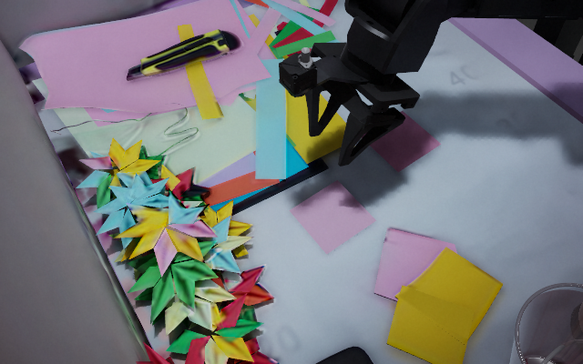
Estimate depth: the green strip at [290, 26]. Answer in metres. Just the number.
0.820

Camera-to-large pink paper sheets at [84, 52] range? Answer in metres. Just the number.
0.795

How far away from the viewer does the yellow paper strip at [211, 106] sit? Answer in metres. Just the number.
0.720

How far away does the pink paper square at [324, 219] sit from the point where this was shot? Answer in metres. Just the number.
0.625

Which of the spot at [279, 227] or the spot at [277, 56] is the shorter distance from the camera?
spot at [279, 227]

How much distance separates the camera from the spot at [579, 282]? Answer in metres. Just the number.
0.568

